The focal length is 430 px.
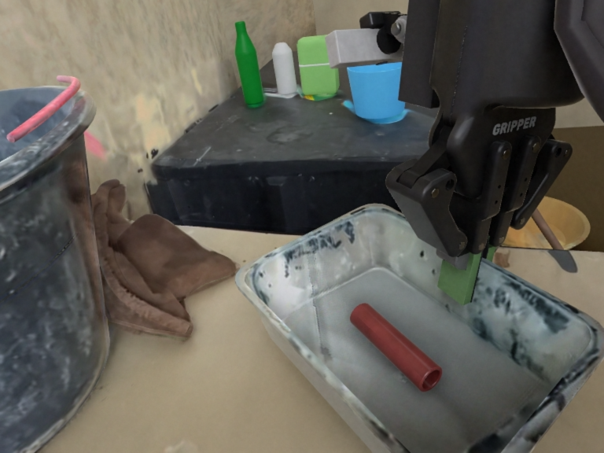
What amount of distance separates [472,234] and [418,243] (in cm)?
6.2

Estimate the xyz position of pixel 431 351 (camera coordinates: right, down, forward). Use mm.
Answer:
(81, 78, 268)

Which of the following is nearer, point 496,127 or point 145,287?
point 496,127

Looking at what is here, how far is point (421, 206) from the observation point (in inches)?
8.18

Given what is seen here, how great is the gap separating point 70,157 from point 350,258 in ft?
0.657

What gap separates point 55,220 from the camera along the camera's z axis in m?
0.241

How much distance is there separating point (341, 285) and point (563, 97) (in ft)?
0.636

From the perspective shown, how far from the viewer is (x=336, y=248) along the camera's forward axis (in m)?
0.321

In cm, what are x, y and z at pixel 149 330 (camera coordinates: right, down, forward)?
(-12.4, 8.4, 34.9)

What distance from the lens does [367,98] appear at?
2.753 ft

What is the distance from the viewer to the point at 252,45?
1.002 metres

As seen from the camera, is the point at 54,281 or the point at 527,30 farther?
the point at 54,281

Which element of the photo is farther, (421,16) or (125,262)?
(125,262)

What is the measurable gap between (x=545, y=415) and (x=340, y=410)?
0.100 m

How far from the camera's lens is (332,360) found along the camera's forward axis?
0.895ft

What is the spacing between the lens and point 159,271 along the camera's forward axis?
0.394m

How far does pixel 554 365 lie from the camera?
0.234m
